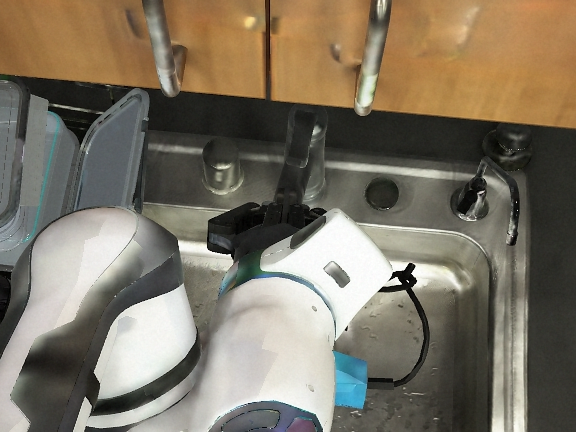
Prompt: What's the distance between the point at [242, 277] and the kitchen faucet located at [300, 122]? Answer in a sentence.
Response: The distance is about 0.313 meters.

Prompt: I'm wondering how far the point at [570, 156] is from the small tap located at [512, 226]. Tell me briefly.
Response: Approximately 0.322 meters.

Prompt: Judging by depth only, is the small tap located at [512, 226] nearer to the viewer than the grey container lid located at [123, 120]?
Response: Yes

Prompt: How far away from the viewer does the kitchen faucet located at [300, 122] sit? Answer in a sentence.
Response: The depth is 0.903 meters.

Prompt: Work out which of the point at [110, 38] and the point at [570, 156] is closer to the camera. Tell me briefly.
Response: Going with the point at [110, 38].

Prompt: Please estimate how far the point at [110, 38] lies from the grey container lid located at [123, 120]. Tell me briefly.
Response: About 0.473 meters, straight-line.

